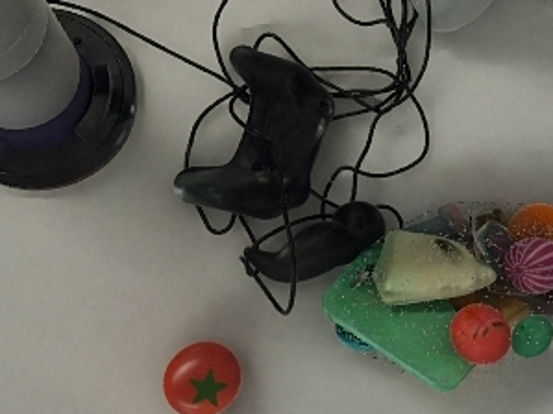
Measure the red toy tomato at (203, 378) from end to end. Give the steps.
Actual size ≈ 6.1 cm
Endpoints: (173, 409), (231, 351)
Size in the image = √((231 − 173)² + (409 − 351)²) = 82 px
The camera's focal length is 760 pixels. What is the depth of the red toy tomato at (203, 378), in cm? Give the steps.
Depth = focal length × actual size ÷ size in the image = 760 × 6.1 ÷ 82 = 56.5 cm
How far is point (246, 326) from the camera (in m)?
0.65
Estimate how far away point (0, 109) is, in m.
0.54
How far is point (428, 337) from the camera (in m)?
0.60
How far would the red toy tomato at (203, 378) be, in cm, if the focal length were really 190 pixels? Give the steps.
Depth = focal length × actual size ÷ size in the image = 190 × 6.1 ÷ 82 = 14.1 cm
